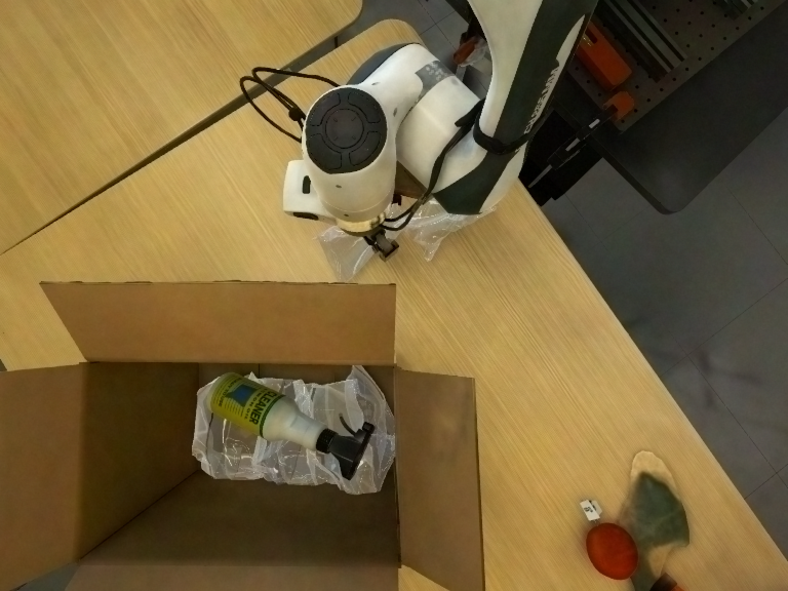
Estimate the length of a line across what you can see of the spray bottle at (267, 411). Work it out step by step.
True size ~ 6.5 cm
Endpoints: (255, 434), (277, 392)
Size in pixels = sqrt((277 - 255)**2 + (434 - 392)**2) = 47 px
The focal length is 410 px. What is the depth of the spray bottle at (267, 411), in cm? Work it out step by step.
Distance from the camera = focal length * true size / size in pixels = 410 * 6.5 / 47 = 56.7 cm
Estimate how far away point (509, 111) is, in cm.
29.0
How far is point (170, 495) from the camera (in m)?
0.58
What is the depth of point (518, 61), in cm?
25.6
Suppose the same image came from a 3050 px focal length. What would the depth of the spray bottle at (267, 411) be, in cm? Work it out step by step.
Distance from the camera = focal length * true size / size in pixels = 3050 * 6.5 / 47 = 421.8 cm
